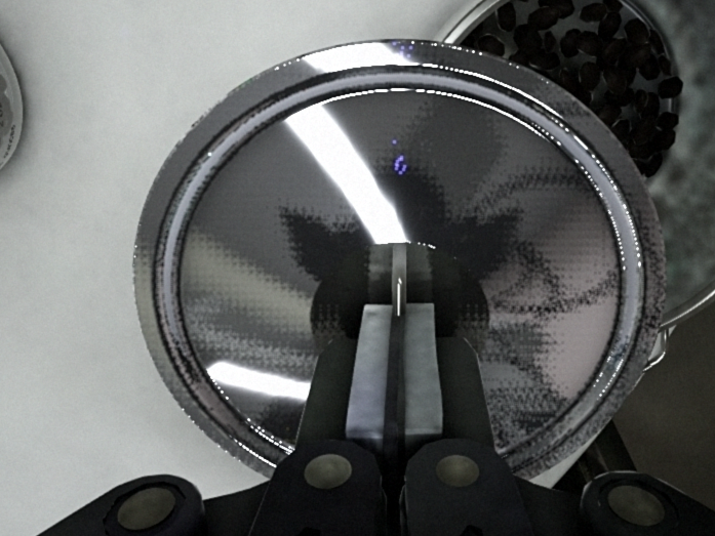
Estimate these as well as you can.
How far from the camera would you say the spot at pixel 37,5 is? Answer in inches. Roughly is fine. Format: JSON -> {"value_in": 8}
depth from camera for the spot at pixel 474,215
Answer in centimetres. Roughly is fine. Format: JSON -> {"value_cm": 11}
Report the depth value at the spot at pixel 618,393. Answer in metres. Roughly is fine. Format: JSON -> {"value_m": 0.12}
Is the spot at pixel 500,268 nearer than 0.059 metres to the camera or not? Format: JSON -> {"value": false}
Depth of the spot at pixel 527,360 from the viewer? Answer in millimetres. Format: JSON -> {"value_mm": 118}
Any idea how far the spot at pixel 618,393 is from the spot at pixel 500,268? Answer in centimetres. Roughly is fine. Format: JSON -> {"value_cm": 4}
